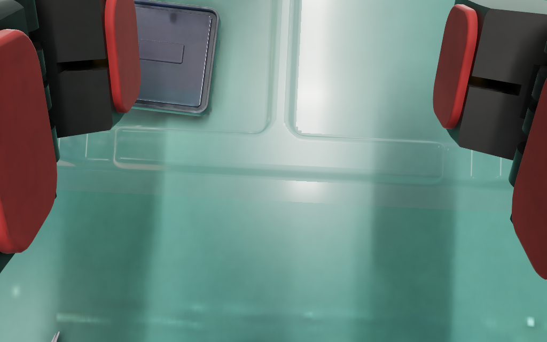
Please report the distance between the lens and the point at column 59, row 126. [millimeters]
About 130 mm

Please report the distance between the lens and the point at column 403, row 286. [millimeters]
About 236 mm

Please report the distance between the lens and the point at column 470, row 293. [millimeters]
About 235 mm

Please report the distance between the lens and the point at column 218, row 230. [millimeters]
About 238 mm

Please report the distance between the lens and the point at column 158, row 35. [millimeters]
About 234 mm

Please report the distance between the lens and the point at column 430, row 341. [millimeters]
About 234 mm

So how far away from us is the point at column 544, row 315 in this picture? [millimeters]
About 234 mm

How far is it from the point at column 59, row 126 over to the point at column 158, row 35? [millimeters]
About 117 mm

